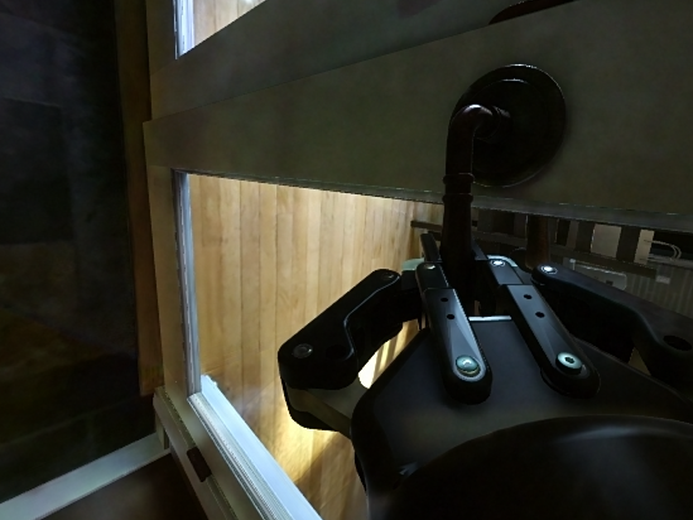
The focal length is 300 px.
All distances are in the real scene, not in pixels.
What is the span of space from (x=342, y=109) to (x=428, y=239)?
0.170 m

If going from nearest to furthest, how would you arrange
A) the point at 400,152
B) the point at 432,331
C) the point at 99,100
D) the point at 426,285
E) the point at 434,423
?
the point at 434,423 → the point at 432,331 → the point at 426,285 → the point at 400,152 → the point at 99,100

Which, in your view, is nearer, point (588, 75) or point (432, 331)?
point (432, 331)

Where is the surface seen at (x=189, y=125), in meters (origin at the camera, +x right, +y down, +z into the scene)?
(-0.261, -0.240, 0.551)

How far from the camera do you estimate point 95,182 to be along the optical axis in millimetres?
810

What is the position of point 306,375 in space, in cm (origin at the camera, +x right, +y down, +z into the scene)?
(-0.9, 3.1, 8.9)

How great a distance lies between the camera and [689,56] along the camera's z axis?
0.103m

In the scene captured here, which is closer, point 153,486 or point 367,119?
point 367,119

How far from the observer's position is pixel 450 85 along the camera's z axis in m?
0.185

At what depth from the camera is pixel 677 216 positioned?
118mm

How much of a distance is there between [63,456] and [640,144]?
4.238 ft

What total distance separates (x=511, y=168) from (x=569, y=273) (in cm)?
7.6

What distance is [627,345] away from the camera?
10.0 cm

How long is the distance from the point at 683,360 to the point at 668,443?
63 mm

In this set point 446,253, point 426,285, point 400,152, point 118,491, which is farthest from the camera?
point 118,491

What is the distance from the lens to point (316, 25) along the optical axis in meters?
0.301

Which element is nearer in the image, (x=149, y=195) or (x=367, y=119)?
(x=367, y=119)

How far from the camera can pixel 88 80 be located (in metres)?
0.750

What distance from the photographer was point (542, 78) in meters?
0.139

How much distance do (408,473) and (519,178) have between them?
157 mm

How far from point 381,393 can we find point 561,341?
0.051 m

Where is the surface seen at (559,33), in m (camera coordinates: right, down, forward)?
(0.113, -0.118, 0.135)

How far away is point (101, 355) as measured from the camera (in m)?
0.922
